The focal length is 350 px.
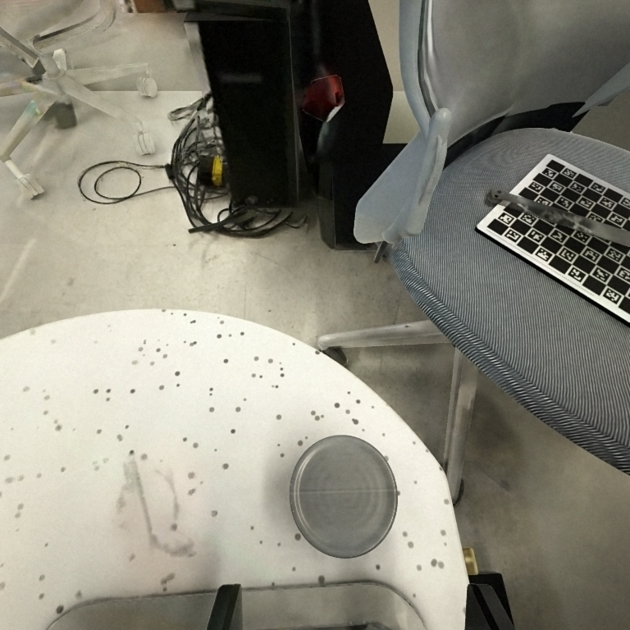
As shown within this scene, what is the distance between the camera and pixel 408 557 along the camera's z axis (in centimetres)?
18.0

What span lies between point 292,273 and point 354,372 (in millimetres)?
324

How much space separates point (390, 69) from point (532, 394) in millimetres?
1587

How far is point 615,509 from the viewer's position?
2.256 ft

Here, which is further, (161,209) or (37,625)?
(161,209)

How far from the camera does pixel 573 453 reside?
73.8 centimetres

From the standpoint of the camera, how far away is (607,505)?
2.267ft

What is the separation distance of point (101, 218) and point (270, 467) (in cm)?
112.8

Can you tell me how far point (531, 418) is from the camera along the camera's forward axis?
2.536 ft

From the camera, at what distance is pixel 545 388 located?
0.363m

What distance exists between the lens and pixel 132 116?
1.154m

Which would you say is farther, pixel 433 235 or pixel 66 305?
pixel 66 305

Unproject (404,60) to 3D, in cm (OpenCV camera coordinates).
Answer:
(7.1, -20.1, 27.7)

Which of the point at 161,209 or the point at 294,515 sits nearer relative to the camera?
the point at 294,515

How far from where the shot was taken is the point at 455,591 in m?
0.173

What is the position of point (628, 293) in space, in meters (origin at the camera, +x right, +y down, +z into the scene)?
(0.343, -0.024, 0.383)

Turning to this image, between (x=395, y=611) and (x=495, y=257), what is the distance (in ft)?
1.198

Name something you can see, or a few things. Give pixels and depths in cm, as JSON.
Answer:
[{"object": "calibration board", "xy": [583, 272], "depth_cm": 39.5}, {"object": "chair", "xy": [58, 68], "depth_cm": 118.3}, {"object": "grey cylinder", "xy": [357, 517], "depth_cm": 13.4}, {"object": "metal rule", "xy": [544, 214], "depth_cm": 43.6}]
